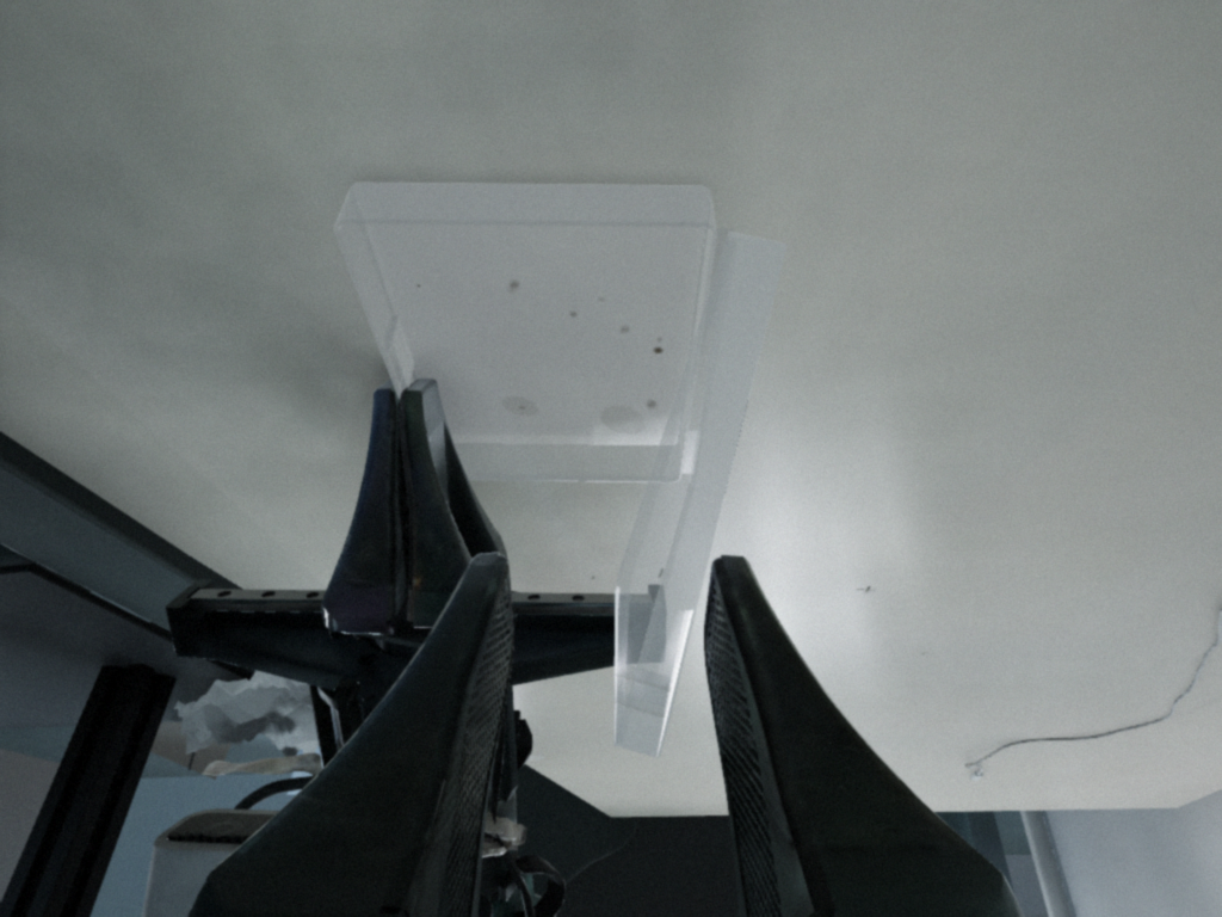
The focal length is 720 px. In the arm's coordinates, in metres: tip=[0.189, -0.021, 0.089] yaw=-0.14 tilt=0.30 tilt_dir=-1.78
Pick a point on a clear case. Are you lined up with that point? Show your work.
Clear case: at (543, 288)
Spot straight below the gripper: (616, 270)
Offset right in the picture ≈ -0.020 m
Offset up in the picture ≈ -0.007 m
Picture right, in the arm's axes = (cos(yaw), sin(yaw)) = (cos(-0.14), sin(-0.14)) = (0.990, -0.140)
Picture up, in the arm's axes = (-sin(yaw), cos(yaw)) = (0.140, 0.990)
Move = offset right × picture right + offset up × picture up = -0.020 × (0.990, -0.140) + (-0.007) × (0.140, 0.990) = (-0.021, -0.004) m
Target = tip + move = (0.189, -0.021) + (-0.021, -0.004) = (0.168, -0.025) m
Length of the move = √((-0.021)² + (-0.004)²) = 0.021 m
Lined up (within 0.02 m)? 0.021 ≥ 0.02, so no
